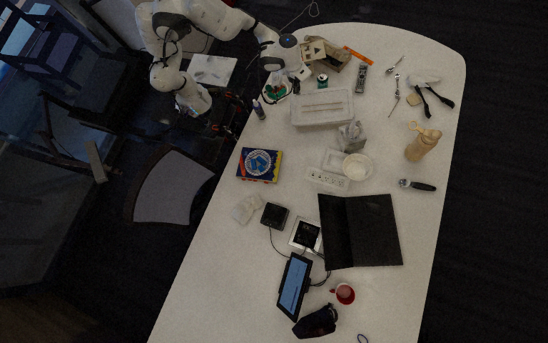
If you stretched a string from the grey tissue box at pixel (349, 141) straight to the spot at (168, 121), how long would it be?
1.04 meters

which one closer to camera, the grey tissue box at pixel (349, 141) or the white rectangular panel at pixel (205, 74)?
The grey tissue box

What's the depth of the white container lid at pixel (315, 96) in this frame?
1.40 meters

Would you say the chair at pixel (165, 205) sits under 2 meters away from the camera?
Yep

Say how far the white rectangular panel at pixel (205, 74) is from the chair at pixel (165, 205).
0.82 meters

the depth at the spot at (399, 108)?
1.43 meters

